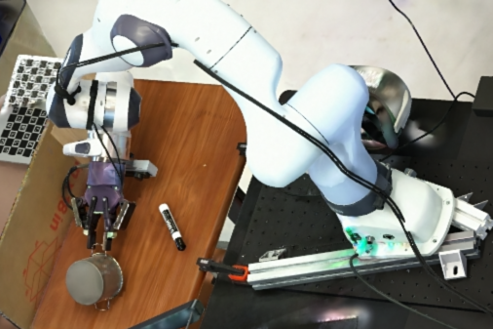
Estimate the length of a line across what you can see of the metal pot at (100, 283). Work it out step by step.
True size ≈ 11.5 cm
Edges: (75, 300), (117, 261)
Size in the image = sqrt((117 - 75)^2 + (300 - 261)^2) = 57 px
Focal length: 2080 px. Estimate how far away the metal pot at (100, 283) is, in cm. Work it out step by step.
Distance from the camera = focal length * true size / size in the image = 2080 * 11.5 / 57 = 419.6 cm
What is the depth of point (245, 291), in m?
4.060
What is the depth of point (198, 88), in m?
4.332
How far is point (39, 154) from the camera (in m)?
4.228
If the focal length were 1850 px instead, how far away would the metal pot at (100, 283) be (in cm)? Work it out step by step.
Distance from the camera = focal length * true size / size in the image = 1850 * 11.5 / 57 = 373.2 cm
